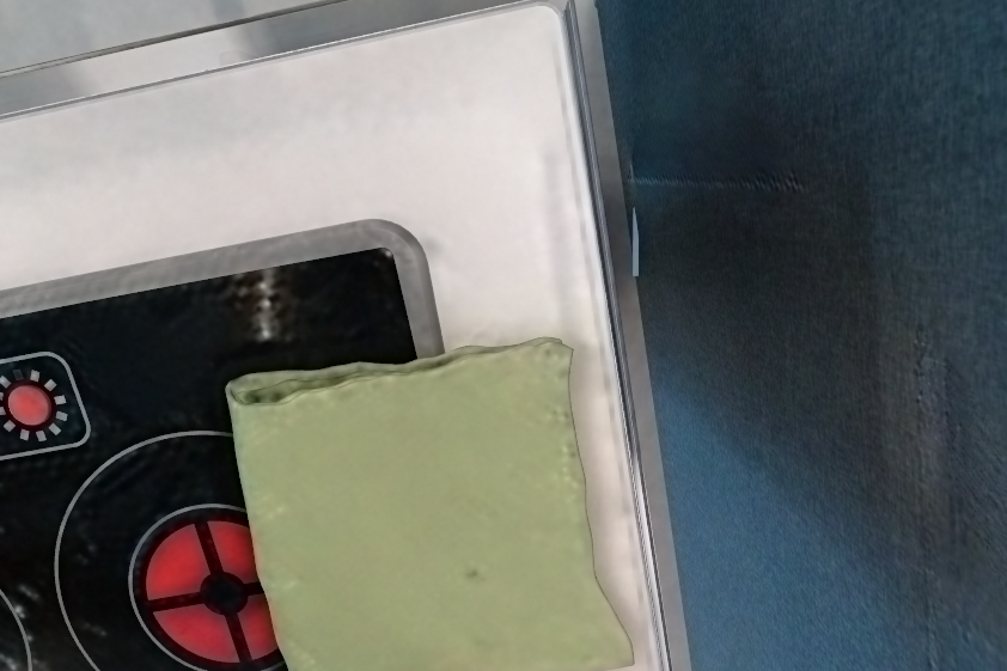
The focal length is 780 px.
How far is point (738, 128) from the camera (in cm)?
48.5
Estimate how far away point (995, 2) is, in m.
0.248
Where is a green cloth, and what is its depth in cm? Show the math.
Pixel: (456, 550)
Opposite edges: (253, 553), (585, 493)
Span in the image = sqrt((585 - 253)^2 + (553 - 493)^2) = 337 px
True span: about 10.2 cm
Depth = focal length * true span / span in the image = 780 * 10.2 / 337 = 23.6 cm
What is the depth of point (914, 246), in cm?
32.0
